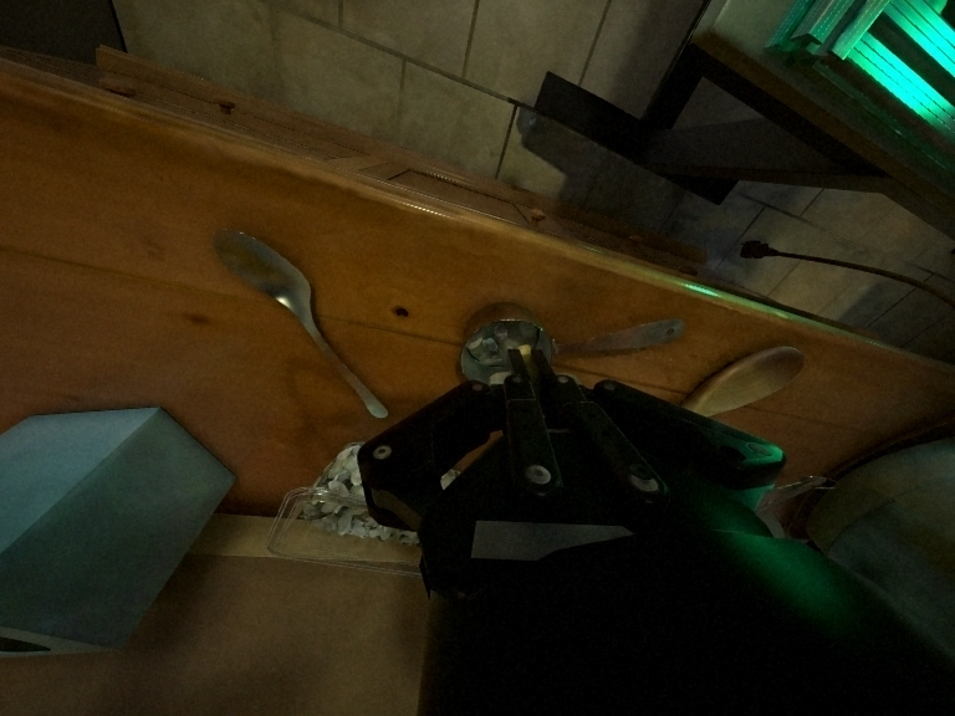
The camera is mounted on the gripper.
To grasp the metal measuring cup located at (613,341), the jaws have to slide right.
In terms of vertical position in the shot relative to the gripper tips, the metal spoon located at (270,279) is further up.
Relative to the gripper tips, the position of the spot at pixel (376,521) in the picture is lower.
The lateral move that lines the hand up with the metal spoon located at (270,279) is 6 in left.
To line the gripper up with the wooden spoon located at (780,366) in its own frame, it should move 9 in right and 1 in down.
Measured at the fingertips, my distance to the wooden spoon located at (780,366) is 9 in.
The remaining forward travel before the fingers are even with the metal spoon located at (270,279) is 1 in.
